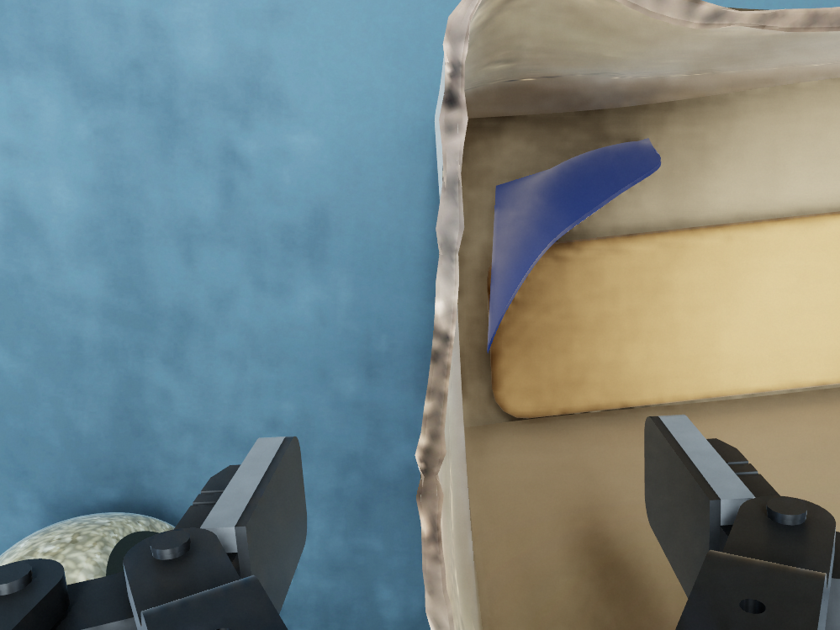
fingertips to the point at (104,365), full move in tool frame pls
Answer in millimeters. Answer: 135 millimeters to the left, 23 millimeters down and 146 millimeters forward
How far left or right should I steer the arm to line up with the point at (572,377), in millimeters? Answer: 40 millimeters to the right
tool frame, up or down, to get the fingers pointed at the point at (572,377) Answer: down
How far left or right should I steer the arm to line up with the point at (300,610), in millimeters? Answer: 67 millimeters to the left
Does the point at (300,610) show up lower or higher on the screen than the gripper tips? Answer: lower
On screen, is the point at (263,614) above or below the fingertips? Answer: below
